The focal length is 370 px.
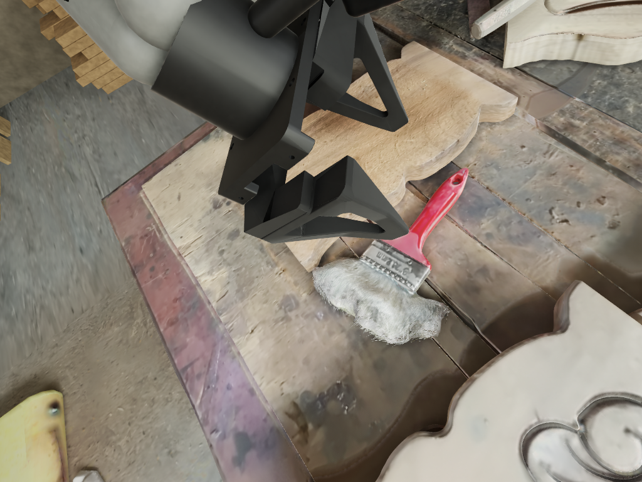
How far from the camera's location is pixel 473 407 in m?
0.288

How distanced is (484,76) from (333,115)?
208 mm

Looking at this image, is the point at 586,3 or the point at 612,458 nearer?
the point at 612,458

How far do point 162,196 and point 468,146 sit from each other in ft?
1.460

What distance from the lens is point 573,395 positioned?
10.71 inches

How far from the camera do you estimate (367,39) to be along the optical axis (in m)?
0.202

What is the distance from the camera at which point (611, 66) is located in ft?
1.498

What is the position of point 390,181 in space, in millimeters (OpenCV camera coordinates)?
(82, -71, 435)

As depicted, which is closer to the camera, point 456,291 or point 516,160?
point 456,291

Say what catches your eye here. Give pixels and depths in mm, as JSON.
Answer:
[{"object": "red handled brush", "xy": [352, 290], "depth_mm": 383}, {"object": "wooden handled chisel", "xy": [496, 19], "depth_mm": 461}]

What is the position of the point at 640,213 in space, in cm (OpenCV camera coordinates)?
(33.0, -2.9, 38.1)

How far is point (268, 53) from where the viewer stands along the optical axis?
0.154 meters

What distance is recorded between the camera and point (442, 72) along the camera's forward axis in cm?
49.3

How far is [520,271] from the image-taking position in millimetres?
386

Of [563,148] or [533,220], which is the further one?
[563,148]

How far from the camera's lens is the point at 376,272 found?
15.94 inches

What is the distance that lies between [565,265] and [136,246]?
551 millimetres

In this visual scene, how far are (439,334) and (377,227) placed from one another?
212mm
